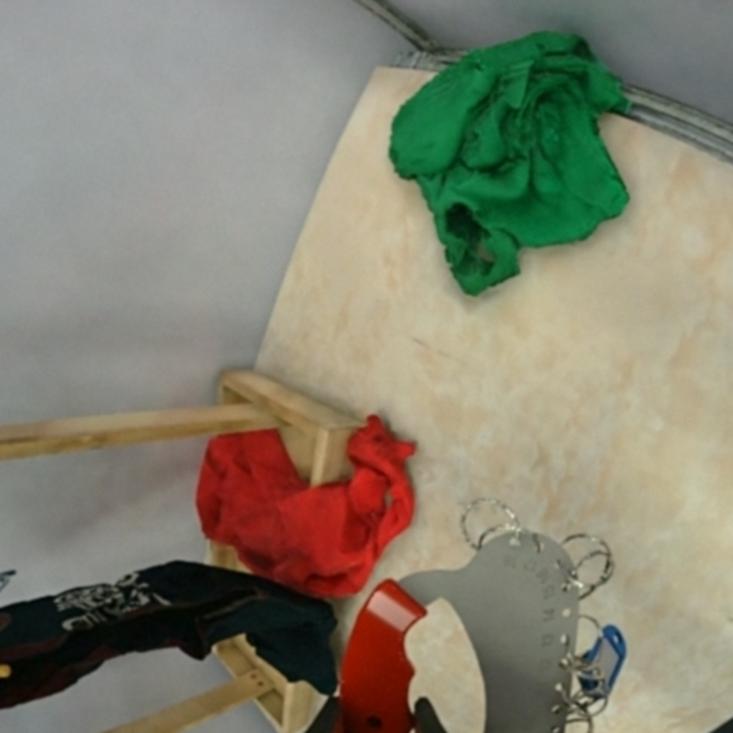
[request] From the wrist camera view, is the red cloth near x=328, y=522 on the gripper's left side?
[reply] Yes
[request] Left or right of the gripper: the green cloth near x=495, y=139?
[reply] Right
[request] Aligning with the wooden clothes rack near x=293, y=411. Lateral correction? Vertical correction, in cm? No need to be exact. Don't use digits.
[reply] Left by ten centimetres; up by eighteen centimetres
[request] The gripper needs to line up with the dark blue garment near x=161, y=605; what side-to-side move does that take, in cm? No need to be exact. Don't use digits.
[reply] Left by twenty-one centimetres
[request] How far forward must the end effector still travel before its fingertips come level with the wooden clothes rack near x=293, y=411, in cm? No need to be exact. Don't use digits.
[reply] Thirty centimetres
[request] Robot, how far forward along the gripper's pointing direction is the green cloth near x=495, y=139 from your fingertips, in cm? No need to be exact. Don't use digits.
[reply] Eight centimetres
[request] Distance from the jaw tips to the dark blue garment near x=161, y=605 along the approach axis, in cm? No need to be exact. Don't use digits.
[reply] Twenty centimetres
